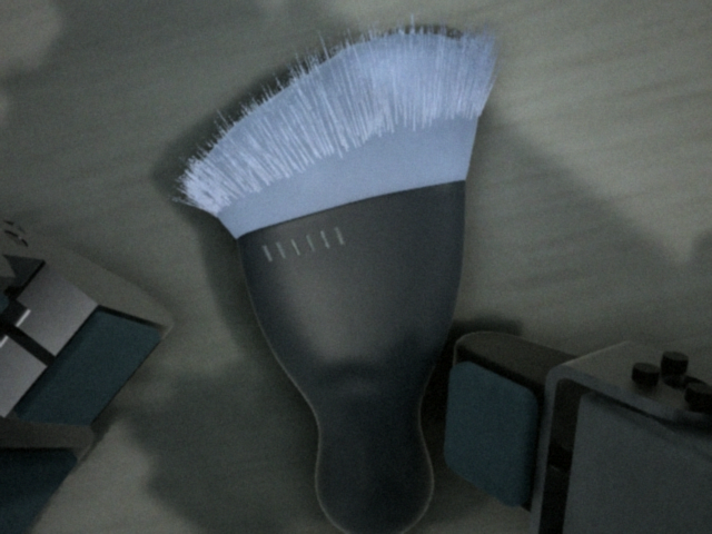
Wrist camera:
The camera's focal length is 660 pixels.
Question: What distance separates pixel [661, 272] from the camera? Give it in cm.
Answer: 12.7 centimetres

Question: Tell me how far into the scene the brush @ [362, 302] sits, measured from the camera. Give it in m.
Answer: 0.118 metres

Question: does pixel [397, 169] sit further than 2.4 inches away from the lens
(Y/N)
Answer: Y

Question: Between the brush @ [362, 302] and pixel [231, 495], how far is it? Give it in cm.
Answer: 6.3 centimetres

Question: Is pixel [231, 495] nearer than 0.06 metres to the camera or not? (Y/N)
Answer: N

